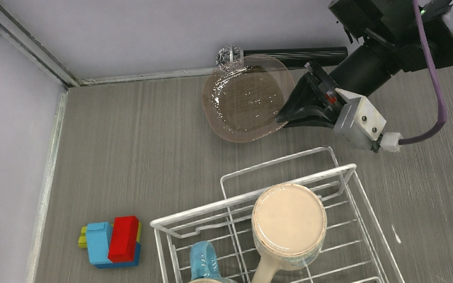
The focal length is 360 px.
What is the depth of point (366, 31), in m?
0.412
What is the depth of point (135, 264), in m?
0.538
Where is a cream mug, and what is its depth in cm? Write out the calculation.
Pixel: (284, 208)
Opposite edges: (252, 232), (325, 233)
Size in pixels = sqrt((325 - 252)**2 + (233 - 232)**2) = 73 px
Actual size ~ 7.1 cm
Distance from the camera = focal length * actual size / size in pixels = 360 * 7.1 / 73 = 35.0 cm
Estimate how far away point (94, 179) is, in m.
0.617
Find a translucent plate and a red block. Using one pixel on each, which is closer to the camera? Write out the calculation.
Translucent plate: at (228, 90), depth ~ 59.3 cm
Red block: at (116, 254), depth ~ 51.4 cm
Depths: 51.4 < 59.3
Answer: red block
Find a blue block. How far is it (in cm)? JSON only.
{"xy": [99, 232], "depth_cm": 52.5}
